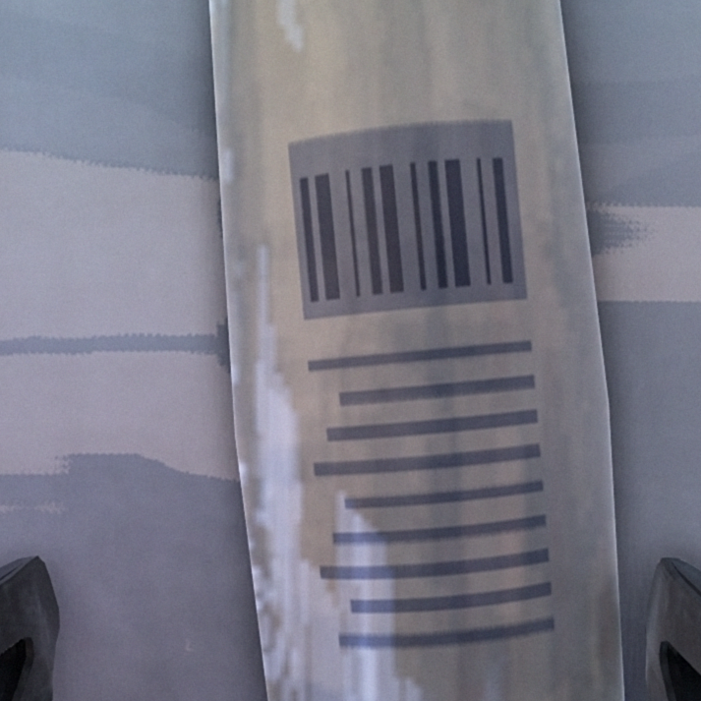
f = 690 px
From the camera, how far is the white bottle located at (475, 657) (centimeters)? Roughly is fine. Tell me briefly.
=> Looks like 9 centimetres.
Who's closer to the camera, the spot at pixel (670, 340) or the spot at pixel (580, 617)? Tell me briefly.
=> The spot at pixel (580, 617), I think.
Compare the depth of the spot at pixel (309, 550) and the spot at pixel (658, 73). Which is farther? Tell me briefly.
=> The spot at pixel (658, 73).
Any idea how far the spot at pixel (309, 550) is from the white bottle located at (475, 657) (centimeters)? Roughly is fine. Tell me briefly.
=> roughly 3 centimetres
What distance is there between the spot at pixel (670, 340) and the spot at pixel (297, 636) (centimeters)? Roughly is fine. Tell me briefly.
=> Best guess: 8 centimetres.
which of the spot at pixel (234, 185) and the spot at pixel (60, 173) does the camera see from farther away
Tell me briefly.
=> The spot at pixel (60, 173) is deeper.
